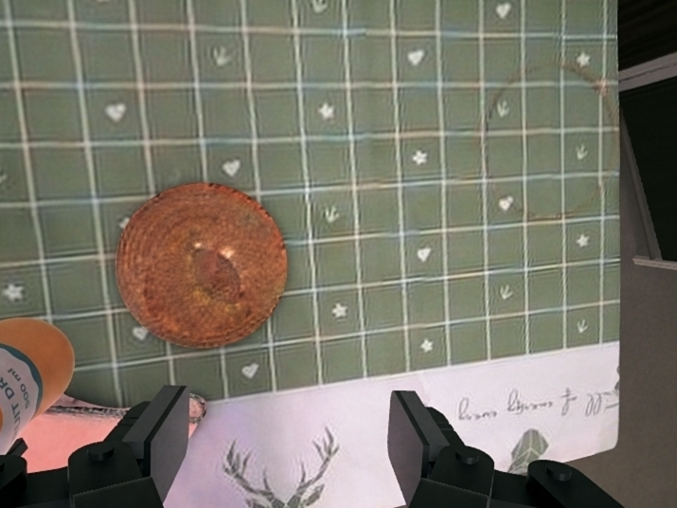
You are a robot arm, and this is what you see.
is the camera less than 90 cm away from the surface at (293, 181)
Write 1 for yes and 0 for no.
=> 1
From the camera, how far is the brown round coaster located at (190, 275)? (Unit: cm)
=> 44.0 cm
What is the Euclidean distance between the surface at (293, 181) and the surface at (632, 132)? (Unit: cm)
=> 121.1 cm
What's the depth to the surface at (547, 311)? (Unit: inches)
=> 21.3 in
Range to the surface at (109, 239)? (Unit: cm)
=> 42.7 cm
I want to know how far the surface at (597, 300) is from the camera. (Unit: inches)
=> 21.9 in
